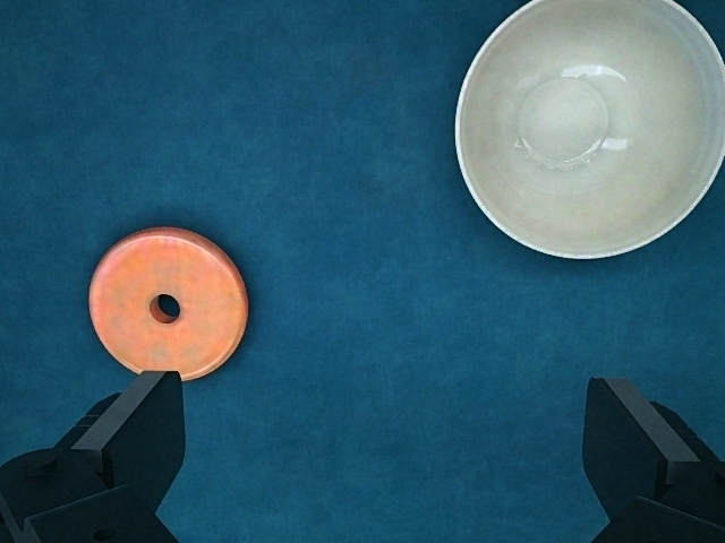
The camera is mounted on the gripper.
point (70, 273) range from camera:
390 millimetres
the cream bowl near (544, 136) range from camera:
354 millimetres
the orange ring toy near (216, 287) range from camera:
372 millimetres
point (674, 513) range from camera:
82 millimetres
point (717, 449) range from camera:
393 millimetres
